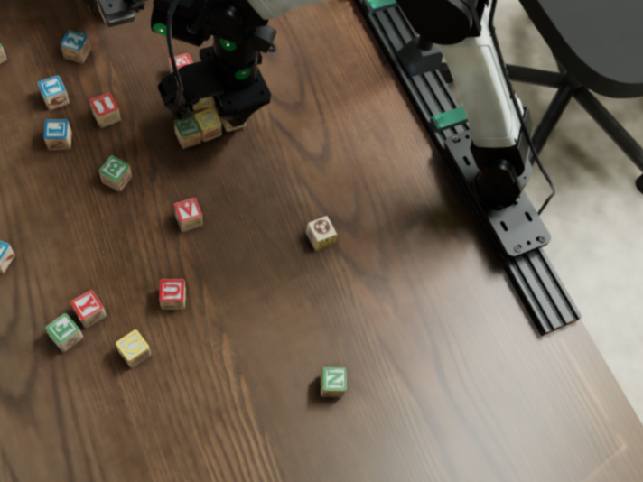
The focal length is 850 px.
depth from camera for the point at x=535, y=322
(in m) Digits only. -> 1.133
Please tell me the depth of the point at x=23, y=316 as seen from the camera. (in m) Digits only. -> 1.074
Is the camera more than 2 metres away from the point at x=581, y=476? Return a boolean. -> false
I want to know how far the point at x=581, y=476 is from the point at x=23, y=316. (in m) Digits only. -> 0.726
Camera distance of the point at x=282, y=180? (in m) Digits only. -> 1.193
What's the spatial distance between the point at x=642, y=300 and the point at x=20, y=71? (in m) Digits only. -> 1.475
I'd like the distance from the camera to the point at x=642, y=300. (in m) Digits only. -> 1.998
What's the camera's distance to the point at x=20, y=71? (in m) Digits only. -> 1.226
